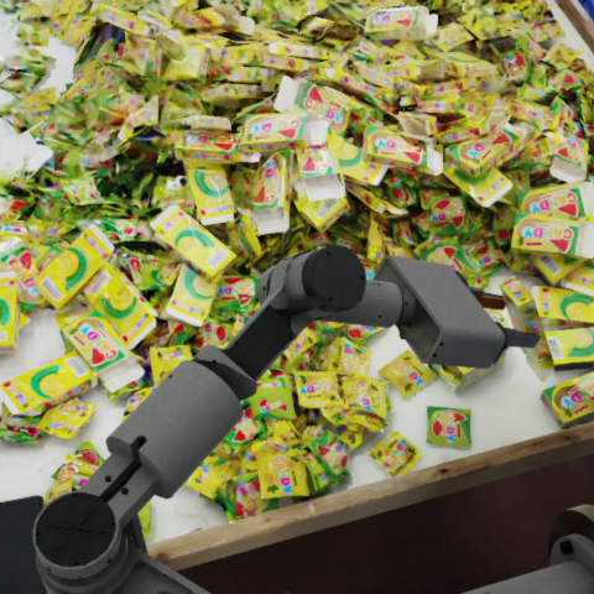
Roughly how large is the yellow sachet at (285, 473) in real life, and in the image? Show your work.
Actual size ≈ 5.8 cm
Edge pixels: (258, 475), (305, 472)
Size in the image = sqrt((305 - 258)^2 + (475 - 472)^2) = 47 px
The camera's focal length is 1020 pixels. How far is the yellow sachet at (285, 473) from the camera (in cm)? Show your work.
Depth = focal length * actual size / size in the image = 1020 * 5.8 / 47 = 125.9 cm
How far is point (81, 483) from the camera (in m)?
1.270
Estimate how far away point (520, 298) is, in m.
1.101
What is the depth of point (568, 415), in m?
1.357
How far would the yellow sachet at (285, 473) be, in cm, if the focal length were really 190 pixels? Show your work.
Depth = focal length * actual size / size in the image = 190 * 5.8 / 47 = 23.4 cm
